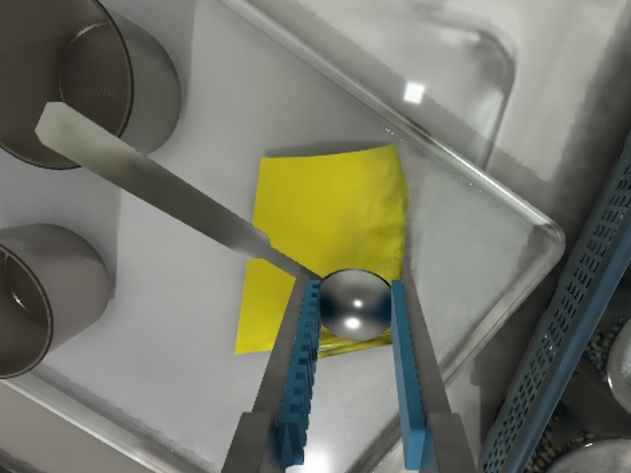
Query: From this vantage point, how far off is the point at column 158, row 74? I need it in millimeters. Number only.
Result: 197
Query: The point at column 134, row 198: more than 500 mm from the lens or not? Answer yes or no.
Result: no
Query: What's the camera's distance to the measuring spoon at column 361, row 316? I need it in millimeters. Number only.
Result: 105
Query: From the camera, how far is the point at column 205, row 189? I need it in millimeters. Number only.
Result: 236
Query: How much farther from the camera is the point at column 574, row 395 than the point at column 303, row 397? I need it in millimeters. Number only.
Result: 118
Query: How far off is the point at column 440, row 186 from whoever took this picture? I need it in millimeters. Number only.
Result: 206
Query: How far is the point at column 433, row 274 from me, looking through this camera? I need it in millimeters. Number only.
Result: 219
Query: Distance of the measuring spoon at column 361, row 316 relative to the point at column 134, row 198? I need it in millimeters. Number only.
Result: 199
